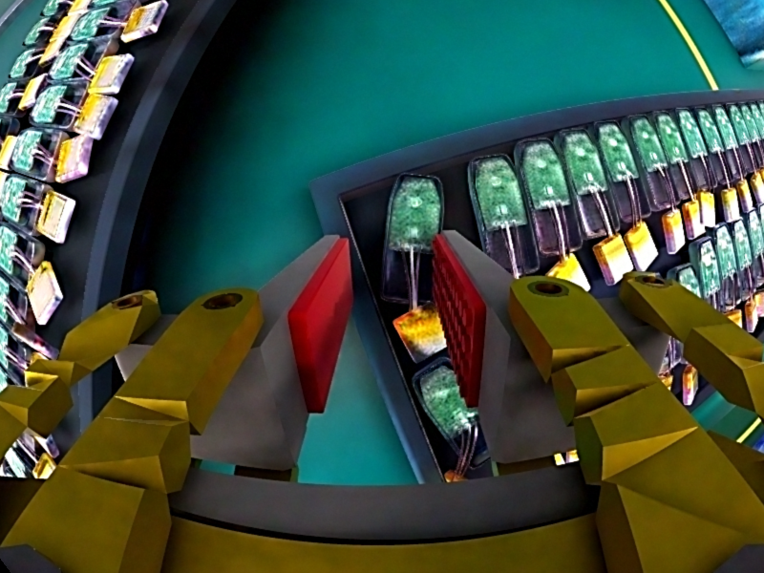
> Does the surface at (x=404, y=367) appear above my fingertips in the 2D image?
no
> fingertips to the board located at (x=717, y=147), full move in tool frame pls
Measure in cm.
18 to the right, 6 up and 3 forward
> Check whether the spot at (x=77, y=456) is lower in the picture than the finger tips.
yes
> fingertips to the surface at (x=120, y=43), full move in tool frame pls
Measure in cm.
12 to the left, 10 up and 2 forward
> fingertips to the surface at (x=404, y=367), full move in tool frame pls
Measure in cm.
0 to the right, 4 down and 1 forward
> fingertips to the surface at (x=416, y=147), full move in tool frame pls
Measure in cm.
1 to the right, 4 up and 3 forward
